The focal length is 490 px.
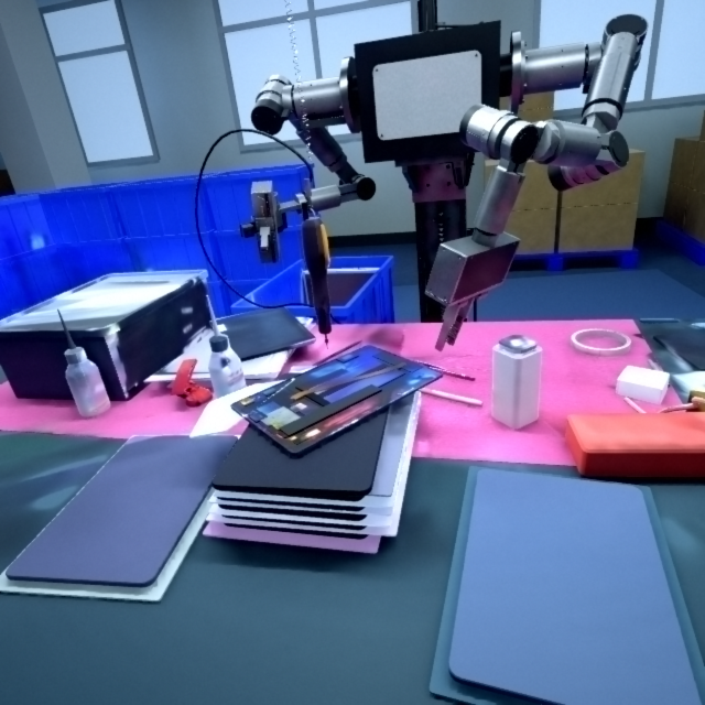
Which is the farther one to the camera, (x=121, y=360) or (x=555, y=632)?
(x=121, y=360)

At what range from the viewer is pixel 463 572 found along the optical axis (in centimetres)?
45.1

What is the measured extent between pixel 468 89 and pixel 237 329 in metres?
0.67

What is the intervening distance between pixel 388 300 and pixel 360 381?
1.36 metres

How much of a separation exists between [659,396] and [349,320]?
0.97m

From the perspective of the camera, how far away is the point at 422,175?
1.28 metres

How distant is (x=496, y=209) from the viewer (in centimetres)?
65.6

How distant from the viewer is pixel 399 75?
1.00 meters

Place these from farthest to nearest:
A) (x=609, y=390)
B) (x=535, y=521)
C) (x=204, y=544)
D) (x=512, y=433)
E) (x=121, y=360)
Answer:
(x=121, y=360) → (x=609, y=390) → (x=512, y=433) → (x=204, y=544) → (x=535, y=521)

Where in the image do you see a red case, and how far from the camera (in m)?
(638, 438), 0.559 m

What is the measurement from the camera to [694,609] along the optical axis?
0.41 metres

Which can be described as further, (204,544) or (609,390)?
(609,390)

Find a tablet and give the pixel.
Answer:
[323,403]

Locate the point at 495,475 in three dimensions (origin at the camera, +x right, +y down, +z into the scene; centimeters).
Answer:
(16.5, 14.2, 56.7)

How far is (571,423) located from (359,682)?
0.38 meters

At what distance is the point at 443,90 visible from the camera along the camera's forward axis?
3.252 ft

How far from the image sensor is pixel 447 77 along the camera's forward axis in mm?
980

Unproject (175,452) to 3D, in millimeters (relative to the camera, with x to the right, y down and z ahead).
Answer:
(-244, 138, 678)

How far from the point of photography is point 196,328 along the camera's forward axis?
1.07m
